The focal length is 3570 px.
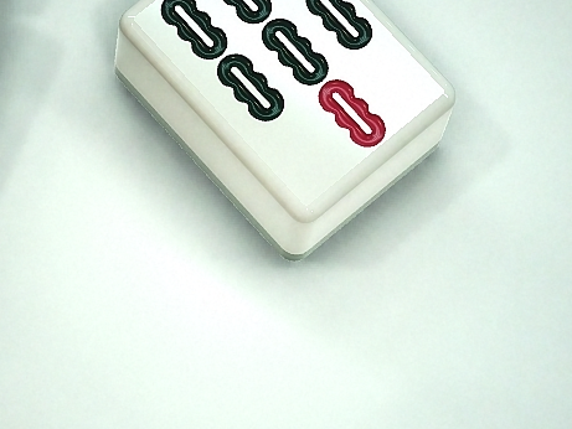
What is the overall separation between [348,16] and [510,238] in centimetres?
4.5

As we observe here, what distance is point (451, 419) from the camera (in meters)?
0.551

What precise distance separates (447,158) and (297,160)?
3.5 cm

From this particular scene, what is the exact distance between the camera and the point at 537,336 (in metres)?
0.557

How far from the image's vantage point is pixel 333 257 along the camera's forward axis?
21.96 inches

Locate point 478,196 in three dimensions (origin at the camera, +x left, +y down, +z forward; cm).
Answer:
(-3.0, -0.3, 56.3)

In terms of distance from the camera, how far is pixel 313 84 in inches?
21.37

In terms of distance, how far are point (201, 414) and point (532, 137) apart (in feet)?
0.231

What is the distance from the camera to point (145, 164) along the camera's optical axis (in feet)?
1.837

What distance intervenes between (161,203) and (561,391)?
69 millimetres

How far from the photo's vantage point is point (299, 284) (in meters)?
0.556

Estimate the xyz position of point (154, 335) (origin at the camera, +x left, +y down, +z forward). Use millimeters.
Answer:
(20, 19, 551)

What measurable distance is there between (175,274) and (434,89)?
5.0 centimetres

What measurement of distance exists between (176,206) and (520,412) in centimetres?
6.2

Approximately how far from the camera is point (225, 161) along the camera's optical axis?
1.791 feet

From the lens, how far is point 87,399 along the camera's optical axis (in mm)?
547

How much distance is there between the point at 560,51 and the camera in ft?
1.878

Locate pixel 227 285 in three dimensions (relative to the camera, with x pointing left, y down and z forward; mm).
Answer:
(9, 11, 555)
